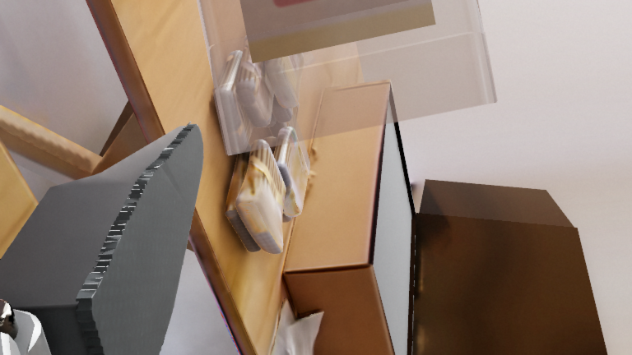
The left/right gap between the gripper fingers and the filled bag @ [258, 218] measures 7.2 cm to the left.
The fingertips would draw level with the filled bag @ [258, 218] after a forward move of 35.5 cm.
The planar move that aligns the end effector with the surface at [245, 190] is 8.1 cm to the left and 22.4 cm down.
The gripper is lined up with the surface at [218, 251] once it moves 10.0 cm to the left and 26.0 cm down.
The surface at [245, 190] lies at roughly 55.8 cm from the camera.
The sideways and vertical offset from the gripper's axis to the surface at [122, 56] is 14.5 cm to the left and 9.7 cm down.
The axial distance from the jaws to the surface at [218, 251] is 33.0 cm.
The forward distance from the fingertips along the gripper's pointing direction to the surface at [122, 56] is 30.4 cm.
